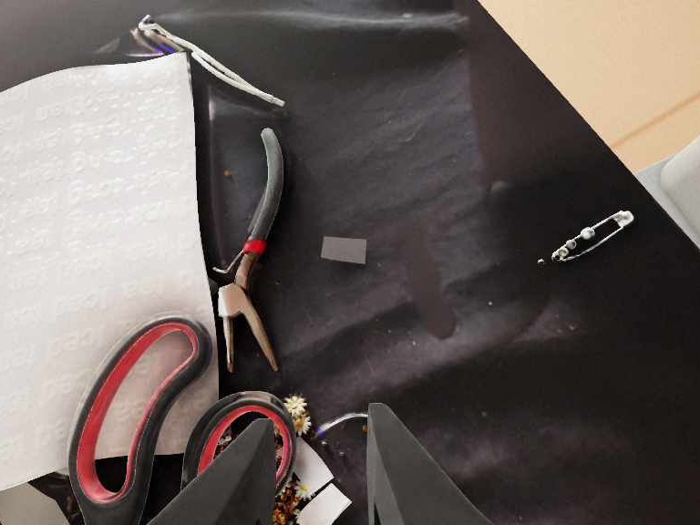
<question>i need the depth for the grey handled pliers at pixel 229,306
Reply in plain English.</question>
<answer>Roughly 19.3 cm.</answer>
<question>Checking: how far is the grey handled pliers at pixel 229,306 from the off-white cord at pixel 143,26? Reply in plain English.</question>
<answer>Looks like 17.0 cm.</answer>
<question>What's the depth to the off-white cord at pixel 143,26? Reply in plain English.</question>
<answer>The off-white cord at pixel 143,26 sits about 24.0 cm away.</answer>
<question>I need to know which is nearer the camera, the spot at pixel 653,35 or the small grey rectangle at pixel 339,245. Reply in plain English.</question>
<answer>Should be the small grey rectangle at pixel 339,245.</answer>
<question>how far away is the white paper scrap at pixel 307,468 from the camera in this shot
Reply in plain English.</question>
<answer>I'd say 17.4 cm.</answer>
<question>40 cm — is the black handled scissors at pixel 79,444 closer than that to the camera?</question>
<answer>yep</answer>
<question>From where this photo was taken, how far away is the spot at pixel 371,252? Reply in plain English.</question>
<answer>Around 19.8 cm.</answer>
